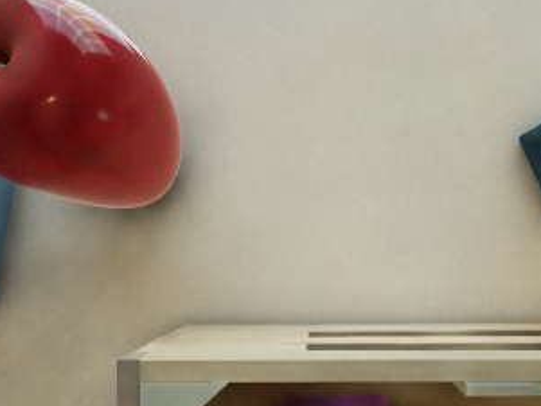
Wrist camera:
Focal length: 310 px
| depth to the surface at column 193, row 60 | 0.191 metres |
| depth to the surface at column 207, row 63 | 0.190 metres |
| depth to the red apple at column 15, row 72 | 0.115 metres |
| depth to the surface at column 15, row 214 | 0.194 metres |
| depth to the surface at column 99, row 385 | 0.170 metres |
